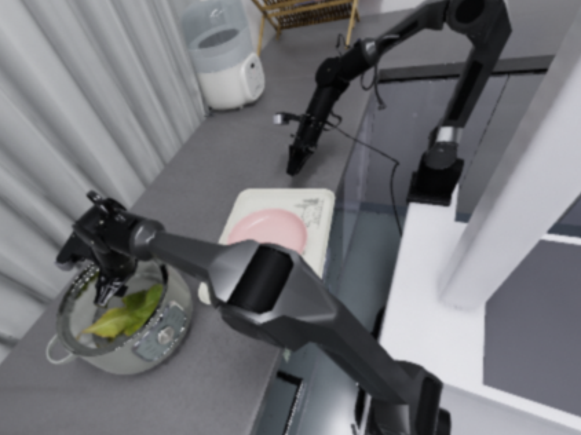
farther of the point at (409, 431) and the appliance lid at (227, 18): the appliance lid at (227, 18)
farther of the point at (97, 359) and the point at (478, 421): the point at (478, 421)
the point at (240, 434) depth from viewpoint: 429 millimetres
